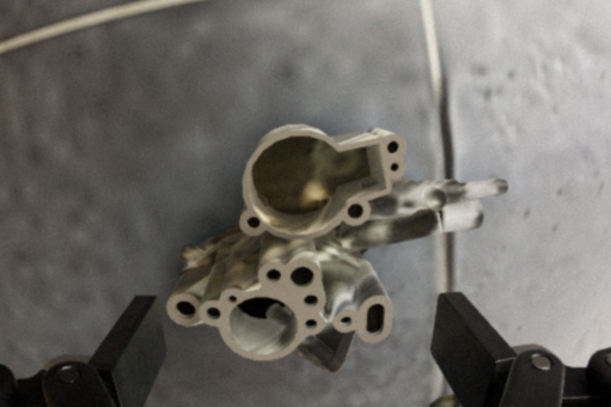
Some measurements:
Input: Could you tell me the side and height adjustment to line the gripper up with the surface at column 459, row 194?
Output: Right: 6.3 centimetres, up: 3.1 centimetres
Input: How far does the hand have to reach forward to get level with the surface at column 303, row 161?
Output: 4.4 centimetres
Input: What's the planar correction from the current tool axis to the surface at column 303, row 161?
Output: Right: 0.3 centimetres, up: 4.1 centimetres
